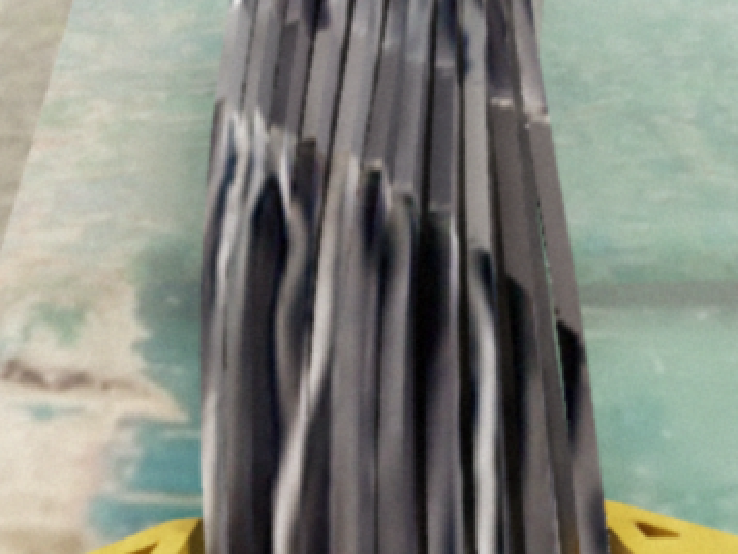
- Has the surface at [315, 160] got more than 200 mm of space between it and the camera?
- Nope
- quick check: the surface at [302, 180] or the surface at [687, 552] closer to cam?
- The surface at [687, 552]
- Check whether the distance from the camera to the surface at [211, 379] exceeds 100 mm.
- Nope
- how far away is the surface at [687, 552] from the surface at [337, 420]
(Unit: mm)
- 47 mm
